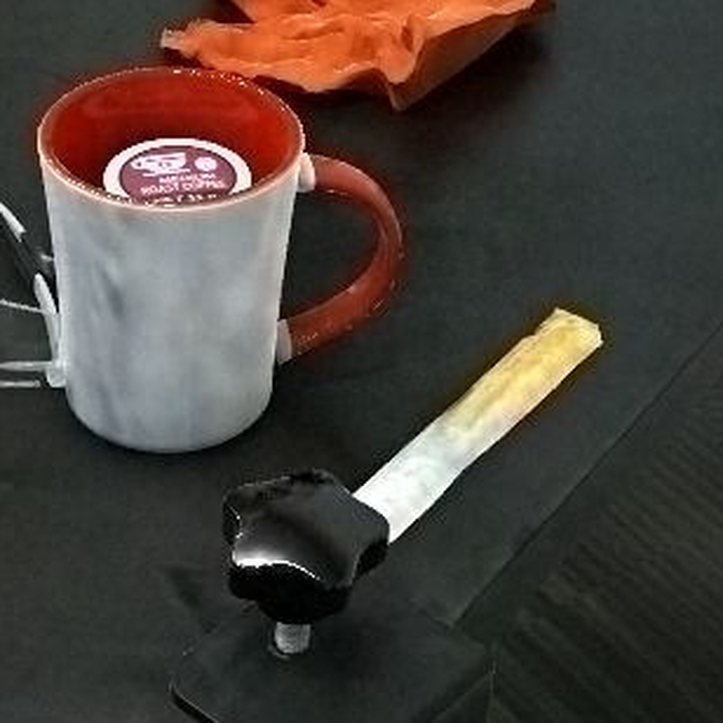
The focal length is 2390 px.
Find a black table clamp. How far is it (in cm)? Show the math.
Location: (278, 674)
Edges: (223, 624), (494, 666)
Apparent size = √((494 - 223)² + (666 - 624)²) = 274 px
Physical size ≈ 8.1 cm
Distance from the camera = focal length × physical size / apparent size = 2390 × 8.1 / 274 = 70.7 cm
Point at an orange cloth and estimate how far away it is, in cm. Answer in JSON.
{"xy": [393, 12], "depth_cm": 108.4}
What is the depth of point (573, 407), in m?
0.874
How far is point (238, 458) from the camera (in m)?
0.838
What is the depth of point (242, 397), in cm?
83.7
